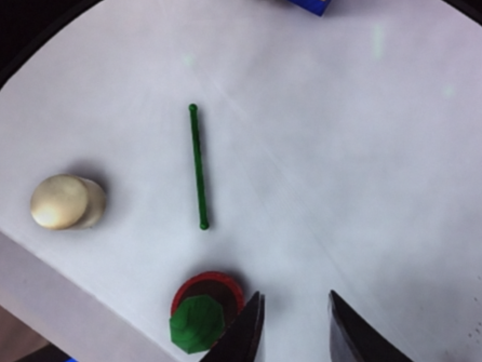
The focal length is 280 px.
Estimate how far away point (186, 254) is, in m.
0.160
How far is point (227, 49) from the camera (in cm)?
18.2
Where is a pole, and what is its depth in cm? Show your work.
Location: (193, 111)
Edge pixels: (193, 103), (205, 229)
Size in the image = sqrt((205 - 193)**2 + (229 - 103)**2) = 127 px
Real size ~ 7.7 cm
Depth = focal length * real size / size in the image = 280 * 7.7 / 127 = 17.0 cm
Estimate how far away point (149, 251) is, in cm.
15.9
